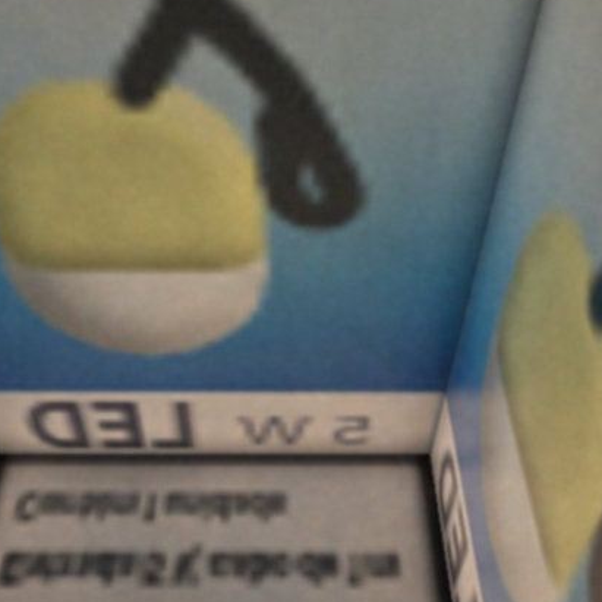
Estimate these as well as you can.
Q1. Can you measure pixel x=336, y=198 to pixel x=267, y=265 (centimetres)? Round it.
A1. Straight line: 1 centimetre.

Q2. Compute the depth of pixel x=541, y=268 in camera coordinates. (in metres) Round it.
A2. Pixel x=541, y=268 sits about 0.06 metres away.

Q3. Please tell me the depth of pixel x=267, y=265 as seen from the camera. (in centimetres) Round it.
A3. Close to 9 centimetres.

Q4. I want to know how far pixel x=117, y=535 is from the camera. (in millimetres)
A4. Estimated at 103 millimetres.

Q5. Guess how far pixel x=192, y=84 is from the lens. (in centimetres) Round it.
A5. Maybe 7 centimetres.

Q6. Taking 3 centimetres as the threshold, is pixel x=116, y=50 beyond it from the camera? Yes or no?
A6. Yes.

